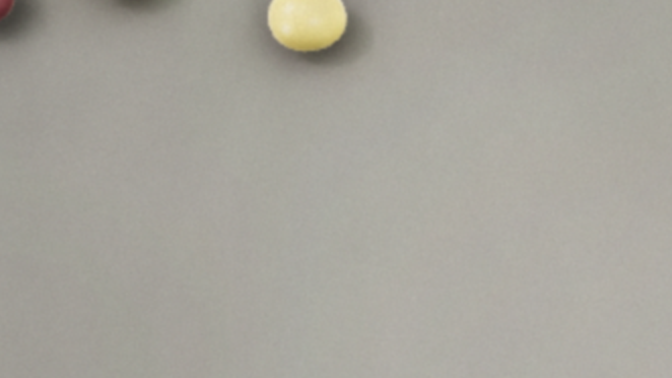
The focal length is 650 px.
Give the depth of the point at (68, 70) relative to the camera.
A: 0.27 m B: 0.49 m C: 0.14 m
C
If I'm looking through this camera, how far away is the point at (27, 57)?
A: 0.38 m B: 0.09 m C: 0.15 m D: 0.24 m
C
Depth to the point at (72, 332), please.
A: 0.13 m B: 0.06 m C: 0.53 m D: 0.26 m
A
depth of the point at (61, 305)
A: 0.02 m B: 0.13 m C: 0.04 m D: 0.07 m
B
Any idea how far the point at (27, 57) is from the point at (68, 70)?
0.01 m.
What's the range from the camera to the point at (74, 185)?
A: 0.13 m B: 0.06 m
A
